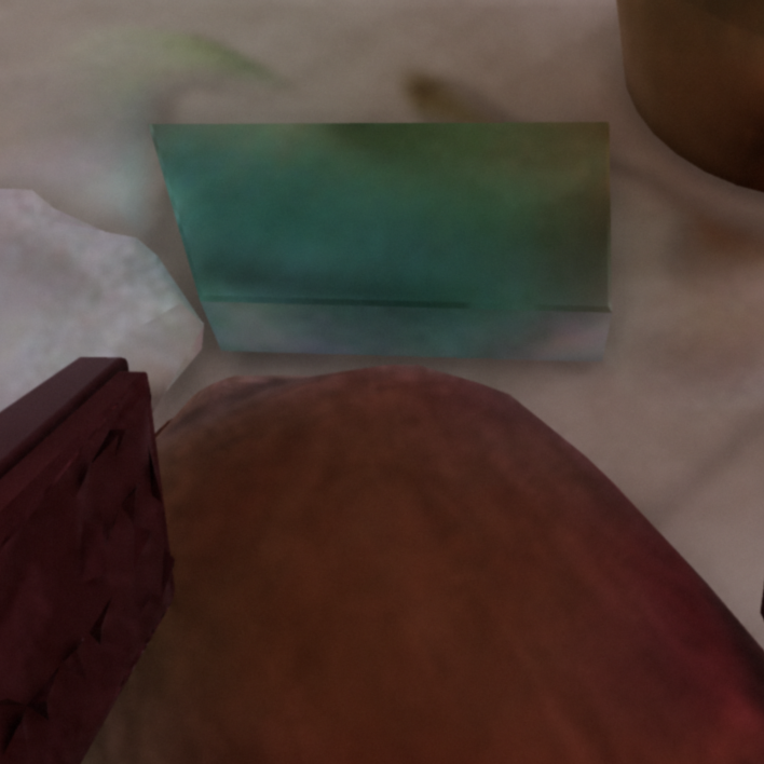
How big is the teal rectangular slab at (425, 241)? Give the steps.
True span ≈ 8.1 cm
Edge pixels: (182, 241), (610, 241)
Span in the image = 610 - 182 = 428 px
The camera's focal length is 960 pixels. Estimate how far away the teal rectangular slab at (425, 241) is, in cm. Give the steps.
Depth = focal length × true span / span in the image = 960 × 8.1 / 428 = 18.2 cm
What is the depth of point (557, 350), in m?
0.185
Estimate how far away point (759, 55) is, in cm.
17.3
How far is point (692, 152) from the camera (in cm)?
21.1
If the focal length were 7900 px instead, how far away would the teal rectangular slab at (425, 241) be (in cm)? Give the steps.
Depth = focal length × true span / span in the image = 7900 × 8.1 / 428 = 149.5 cm
